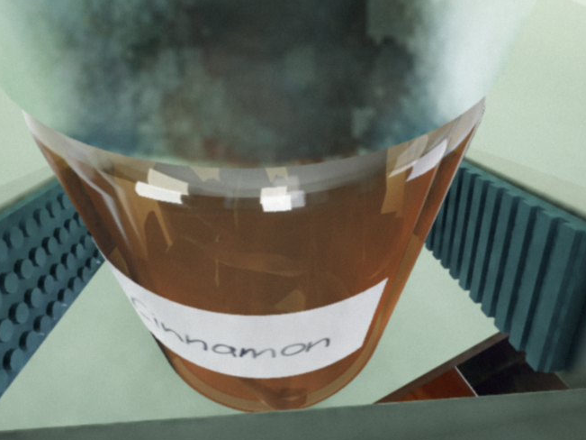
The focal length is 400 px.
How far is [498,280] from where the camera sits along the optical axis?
0.065 m

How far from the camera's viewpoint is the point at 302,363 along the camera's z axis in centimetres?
8.0

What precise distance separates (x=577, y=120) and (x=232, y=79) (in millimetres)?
273

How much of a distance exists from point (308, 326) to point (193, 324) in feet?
0.065

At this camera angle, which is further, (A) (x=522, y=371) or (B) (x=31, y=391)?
(A) (x=522, y=371)

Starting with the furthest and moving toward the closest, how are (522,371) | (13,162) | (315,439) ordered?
(522,371) > (13,162) > (315,439)

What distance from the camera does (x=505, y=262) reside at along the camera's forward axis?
64 millimetres

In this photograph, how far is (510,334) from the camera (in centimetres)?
6.2

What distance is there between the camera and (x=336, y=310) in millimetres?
66

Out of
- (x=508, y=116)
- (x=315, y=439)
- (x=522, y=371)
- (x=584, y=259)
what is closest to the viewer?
(x=315, y=439)

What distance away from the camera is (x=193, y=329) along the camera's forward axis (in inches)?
2.74

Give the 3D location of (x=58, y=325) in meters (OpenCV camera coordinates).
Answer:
(-0.088, 0.040, 0.145)

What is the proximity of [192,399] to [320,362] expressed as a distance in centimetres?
6.8

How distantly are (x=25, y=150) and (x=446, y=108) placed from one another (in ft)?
0.763

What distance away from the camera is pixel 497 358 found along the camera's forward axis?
156.6 centimetres

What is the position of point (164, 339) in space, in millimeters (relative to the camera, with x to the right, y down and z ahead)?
(-28, 26, 84)

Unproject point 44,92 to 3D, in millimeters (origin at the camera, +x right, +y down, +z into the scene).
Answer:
(-24, -12, 37)

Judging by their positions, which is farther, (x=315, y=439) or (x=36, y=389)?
(x=36, y=389)

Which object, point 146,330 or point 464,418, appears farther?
point 146,330

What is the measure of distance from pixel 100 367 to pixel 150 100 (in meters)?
0.131

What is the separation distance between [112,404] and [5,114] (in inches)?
7.58

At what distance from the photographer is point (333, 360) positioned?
0.085m

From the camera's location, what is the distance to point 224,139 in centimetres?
3.6
